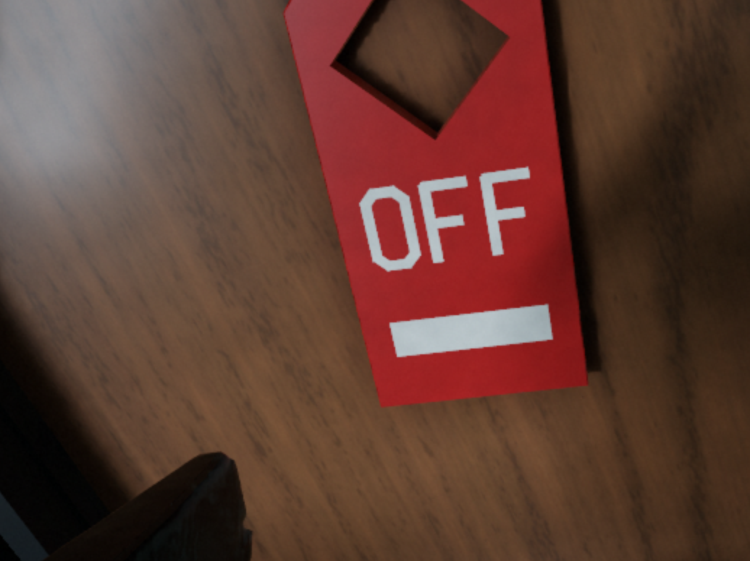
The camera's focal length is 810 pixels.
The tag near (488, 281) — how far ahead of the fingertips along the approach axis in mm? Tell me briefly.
About 69 mm along the axis.
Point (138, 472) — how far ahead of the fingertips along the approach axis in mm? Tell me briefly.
About 74 mm along the axis.
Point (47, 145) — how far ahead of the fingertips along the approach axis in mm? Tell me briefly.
About 79 mm along the axis.
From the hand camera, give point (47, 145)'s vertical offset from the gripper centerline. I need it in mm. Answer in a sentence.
Point (47, 145) is 12 mm up.
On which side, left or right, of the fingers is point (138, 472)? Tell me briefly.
Left, no doubt.
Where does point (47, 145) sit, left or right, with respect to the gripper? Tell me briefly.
Left for point (47, 145).
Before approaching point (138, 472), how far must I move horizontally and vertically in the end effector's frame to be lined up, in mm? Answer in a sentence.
In gripper coordinates, pointing the fingers straight at point (138, 472) calls for a shift of 83 mm left and 67 mm down.
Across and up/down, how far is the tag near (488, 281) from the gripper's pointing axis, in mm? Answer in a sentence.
The gripper should go 2 mm left and 11 mm down.
